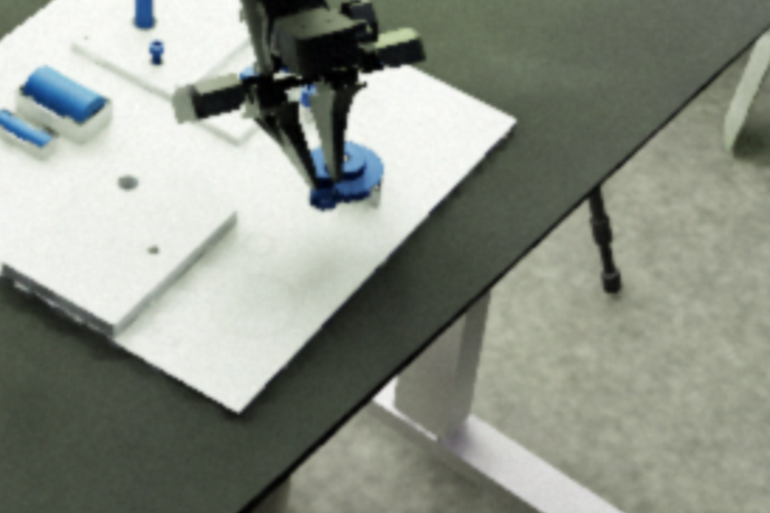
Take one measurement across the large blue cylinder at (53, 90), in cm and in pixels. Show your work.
Physical size ≈ 6.0 cm
Endpoints: (28, 78), (95, 111)
Apparent size = √((95 − 28)² + (111 − 78)²) = 75 px
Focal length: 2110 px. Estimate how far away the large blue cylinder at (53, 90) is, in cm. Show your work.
Distance from the camera = focal length × physical size / apparent size = 2110 × 6.0 / 75 = 168.8 cm
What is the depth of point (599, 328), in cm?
274.7
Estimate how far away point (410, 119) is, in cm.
172.5
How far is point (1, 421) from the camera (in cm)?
145.5
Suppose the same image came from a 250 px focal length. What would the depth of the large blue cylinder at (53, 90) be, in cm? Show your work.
Distance from the camera = focal length × physical size / apparent size = 250 × 6.0 / 75 = 20.0 cm
